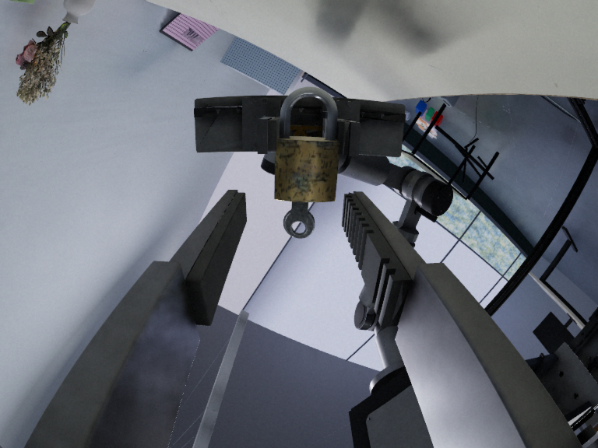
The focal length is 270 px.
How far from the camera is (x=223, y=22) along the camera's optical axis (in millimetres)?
557

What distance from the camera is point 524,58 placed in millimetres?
107

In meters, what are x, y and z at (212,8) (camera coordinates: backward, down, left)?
(-0.443, -0.462, 0.184)

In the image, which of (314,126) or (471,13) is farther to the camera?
(314,126)

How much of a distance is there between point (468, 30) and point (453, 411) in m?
0.20

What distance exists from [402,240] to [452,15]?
169 millimetres

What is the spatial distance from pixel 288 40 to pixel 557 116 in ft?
4.96

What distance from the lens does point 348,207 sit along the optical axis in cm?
8.8

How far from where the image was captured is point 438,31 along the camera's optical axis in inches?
6.00

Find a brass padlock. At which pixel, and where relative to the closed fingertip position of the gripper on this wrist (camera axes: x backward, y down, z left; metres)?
(302,176), offset (-0.001, -0.011, -0.003)

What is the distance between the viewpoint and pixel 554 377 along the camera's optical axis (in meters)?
0.27

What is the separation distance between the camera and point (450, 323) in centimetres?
3.3

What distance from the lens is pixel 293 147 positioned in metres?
0.10

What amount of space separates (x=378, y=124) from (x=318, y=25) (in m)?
0.21

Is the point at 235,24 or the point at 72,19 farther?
the point at 235,24

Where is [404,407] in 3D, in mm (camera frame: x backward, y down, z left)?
(-323, 271, -156)

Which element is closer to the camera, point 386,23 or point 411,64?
point 386,23

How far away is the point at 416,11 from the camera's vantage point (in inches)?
5.69
